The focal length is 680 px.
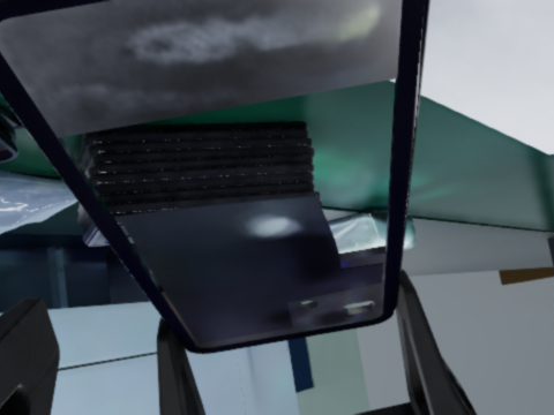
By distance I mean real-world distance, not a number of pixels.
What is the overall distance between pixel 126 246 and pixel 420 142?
1.618 ft

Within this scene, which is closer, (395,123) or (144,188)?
(395,123)

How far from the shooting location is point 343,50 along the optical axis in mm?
113

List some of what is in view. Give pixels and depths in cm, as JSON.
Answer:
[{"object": "black housing", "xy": [269, 268], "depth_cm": 18.0}]

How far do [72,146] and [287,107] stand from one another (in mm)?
152

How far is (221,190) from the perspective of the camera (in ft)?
1.510

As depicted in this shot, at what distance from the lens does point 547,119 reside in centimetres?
58.6

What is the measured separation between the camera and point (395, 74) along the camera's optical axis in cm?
12.0

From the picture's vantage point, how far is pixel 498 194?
100.8 centimetres

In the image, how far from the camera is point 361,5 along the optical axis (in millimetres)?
105

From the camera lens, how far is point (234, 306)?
19.9cm

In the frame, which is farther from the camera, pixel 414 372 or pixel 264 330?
pixel 414 372

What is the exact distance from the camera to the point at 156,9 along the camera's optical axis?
0.330ft

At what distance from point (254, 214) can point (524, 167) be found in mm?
741

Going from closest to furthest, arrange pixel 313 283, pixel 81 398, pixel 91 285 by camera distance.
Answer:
pixel 313 283, pixel 81 398, pixel 91 285

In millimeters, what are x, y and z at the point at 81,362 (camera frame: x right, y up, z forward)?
(-196, -155, 687)

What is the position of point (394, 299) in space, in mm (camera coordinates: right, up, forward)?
(36, -28, 210)

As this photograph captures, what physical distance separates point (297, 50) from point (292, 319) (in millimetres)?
120
